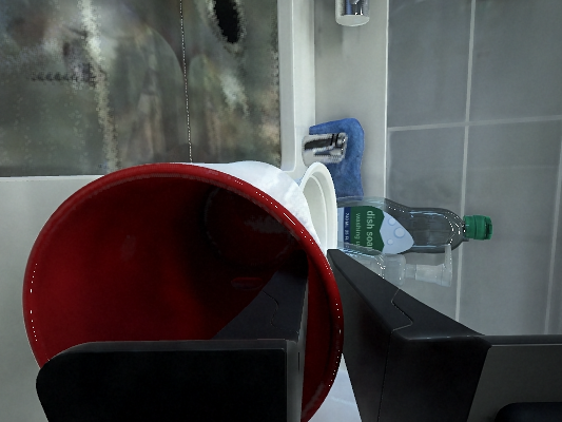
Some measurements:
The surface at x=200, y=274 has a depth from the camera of 0.170m.
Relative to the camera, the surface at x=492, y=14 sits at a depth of 0.378m.
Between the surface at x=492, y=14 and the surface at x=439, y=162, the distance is 0.188m.
